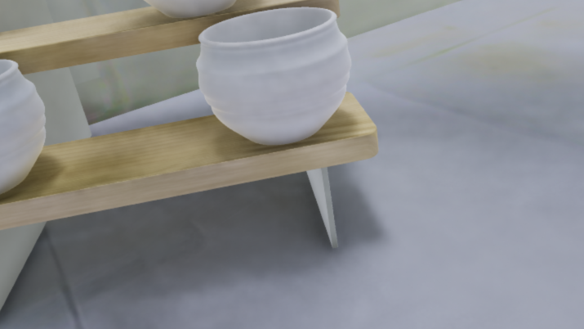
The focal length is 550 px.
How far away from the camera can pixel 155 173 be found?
0.212 m

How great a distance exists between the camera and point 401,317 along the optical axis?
196mm

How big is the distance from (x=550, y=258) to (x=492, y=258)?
2.1 cm

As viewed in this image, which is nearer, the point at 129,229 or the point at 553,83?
the point at 129,229

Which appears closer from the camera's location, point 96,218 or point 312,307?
point 312,307

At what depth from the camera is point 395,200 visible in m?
0.265

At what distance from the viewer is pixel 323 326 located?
198mm

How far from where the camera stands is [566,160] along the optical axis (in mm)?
273

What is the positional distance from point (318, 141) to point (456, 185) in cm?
9.0

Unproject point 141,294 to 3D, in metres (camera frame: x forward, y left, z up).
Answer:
(0.232, 0.064, -0.055)

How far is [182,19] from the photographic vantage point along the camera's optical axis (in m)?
0.242

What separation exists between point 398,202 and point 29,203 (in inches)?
6.35

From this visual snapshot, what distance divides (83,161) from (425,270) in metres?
0.149

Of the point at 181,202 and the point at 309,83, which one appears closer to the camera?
the point at 309,83

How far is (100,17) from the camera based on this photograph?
10.96 inches

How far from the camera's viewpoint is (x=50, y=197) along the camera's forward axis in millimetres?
209

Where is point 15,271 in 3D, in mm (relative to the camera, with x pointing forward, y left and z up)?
(256, 130, -50)
